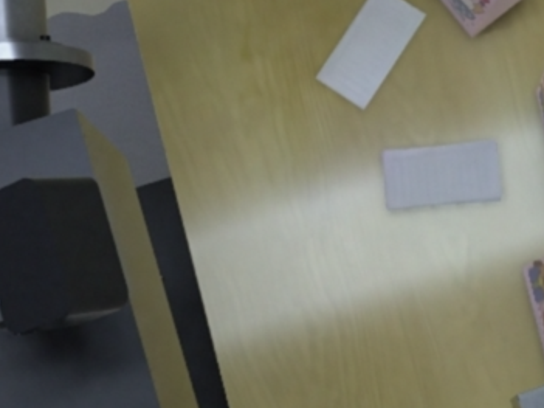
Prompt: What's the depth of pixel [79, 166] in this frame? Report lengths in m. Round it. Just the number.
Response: 1.5

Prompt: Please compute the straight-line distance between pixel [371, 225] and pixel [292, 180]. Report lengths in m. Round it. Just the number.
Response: 0.1

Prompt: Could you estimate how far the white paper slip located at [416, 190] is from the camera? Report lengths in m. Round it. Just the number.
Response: 2.0

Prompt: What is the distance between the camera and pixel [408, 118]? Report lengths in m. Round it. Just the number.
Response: 2.0

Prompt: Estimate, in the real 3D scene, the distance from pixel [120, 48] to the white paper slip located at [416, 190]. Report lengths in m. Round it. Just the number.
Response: 1.0

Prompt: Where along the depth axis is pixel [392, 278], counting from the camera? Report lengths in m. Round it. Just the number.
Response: 2.0

